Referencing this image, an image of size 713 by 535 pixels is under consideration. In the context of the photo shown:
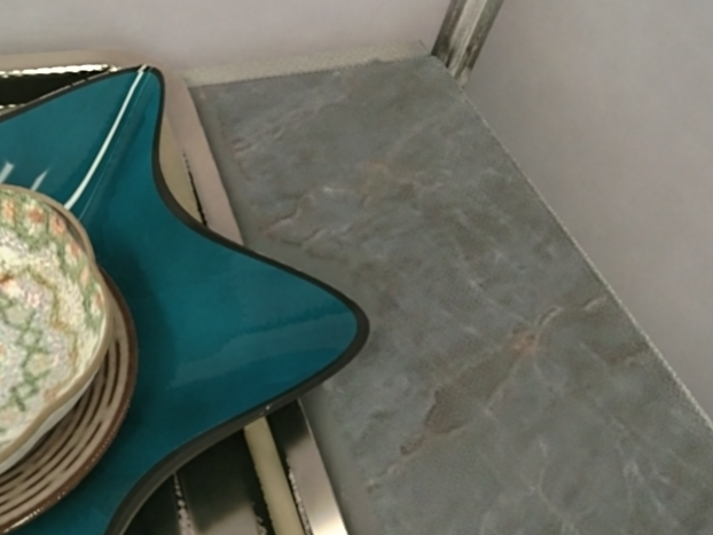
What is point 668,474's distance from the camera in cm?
25.7

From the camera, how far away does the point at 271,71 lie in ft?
1.173

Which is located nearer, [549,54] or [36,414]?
[36,414]

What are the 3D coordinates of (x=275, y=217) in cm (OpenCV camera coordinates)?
(-3.3, -2.1, 28.5)

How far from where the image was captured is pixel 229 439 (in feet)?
0.742

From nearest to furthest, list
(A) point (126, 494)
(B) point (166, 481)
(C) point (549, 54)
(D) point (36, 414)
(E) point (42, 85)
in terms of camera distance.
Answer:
(A) point (126, 494) < (D) point (36, 414) < (B) point (166, 481) < (E) point (42, 85) < (C) point (549, 54)

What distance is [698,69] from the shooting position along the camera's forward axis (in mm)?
299

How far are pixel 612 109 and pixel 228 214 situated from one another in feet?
0.651

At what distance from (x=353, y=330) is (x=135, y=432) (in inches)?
2.79

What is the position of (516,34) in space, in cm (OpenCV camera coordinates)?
(8.7, -12.7, 38.3)

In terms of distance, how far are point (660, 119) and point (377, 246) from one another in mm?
145

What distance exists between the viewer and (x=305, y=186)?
298 millimetres

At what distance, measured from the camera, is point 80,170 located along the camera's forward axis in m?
0.248

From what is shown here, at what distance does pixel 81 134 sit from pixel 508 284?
17.6cm

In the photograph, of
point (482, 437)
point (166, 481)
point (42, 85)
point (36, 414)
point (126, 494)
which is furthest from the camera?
point (42, 85)

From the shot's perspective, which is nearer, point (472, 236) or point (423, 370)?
point (423, 370)

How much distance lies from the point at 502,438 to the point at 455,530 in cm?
3.9

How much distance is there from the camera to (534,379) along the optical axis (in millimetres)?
267

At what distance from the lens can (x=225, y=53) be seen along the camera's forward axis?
0.355 meters

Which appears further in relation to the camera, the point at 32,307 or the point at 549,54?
the point at 549,54

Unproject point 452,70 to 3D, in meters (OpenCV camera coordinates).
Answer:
(0.056, -0.116, 0.411)

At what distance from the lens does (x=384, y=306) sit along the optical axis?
27.1 cm

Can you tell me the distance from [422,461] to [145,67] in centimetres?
17.4
